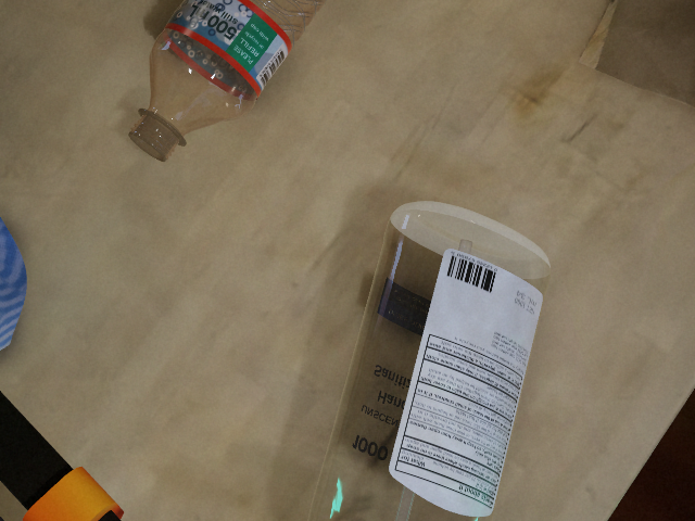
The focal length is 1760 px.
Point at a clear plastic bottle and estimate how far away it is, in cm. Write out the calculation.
Location: (189, 89)
Opposite edges: (165, 27), (260, 93)
Size in pixels = √((260 - 165)² + (93 - 27)²) = 116 px
True size ≈ 6.3 cm
Distance = focal length · true size / size in pixels = 1760 · 6.3 / 116 = 95.6 cm
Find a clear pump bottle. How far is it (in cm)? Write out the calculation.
Location: (456, 291)
Opposite edges: (352, 356), (521, 396)
Size in pixels = √((521 - 352)² + (396 - 356)²) = 174 px
True size ≈ 9.1 cm
Distance = focal length · true size / size in pixels = 1760 · 9.1 / 174 = 92.0 cm
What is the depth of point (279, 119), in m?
0.993
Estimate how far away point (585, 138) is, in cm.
98.8
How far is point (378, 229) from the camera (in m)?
0.973
